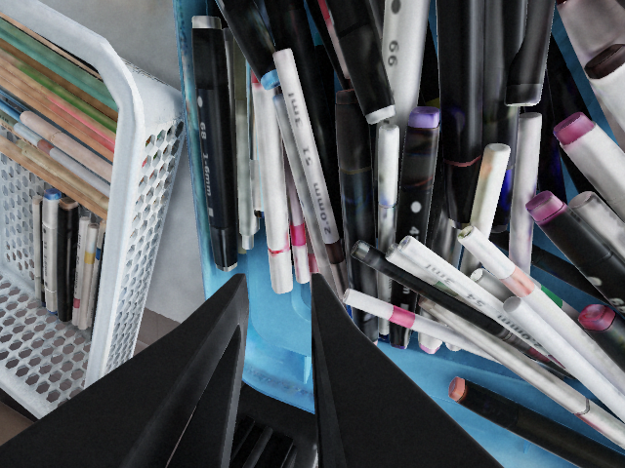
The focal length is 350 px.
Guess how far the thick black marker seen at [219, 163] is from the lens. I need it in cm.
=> 20.9
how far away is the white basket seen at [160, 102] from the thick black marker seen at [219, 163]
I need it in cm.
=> 4.5
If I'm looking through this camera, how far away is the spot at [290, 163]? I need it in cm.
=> 19.0
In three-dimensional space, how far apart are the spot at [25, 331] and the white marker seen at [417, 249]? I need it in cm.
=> 40.8
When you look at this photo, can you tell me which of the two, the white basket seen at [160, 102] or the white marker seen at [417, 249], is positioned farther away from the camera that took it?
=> white basket
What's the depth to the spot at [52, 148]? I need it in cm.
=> 27.7
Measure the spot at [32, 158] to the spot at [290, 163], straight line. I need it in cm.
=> 24.8
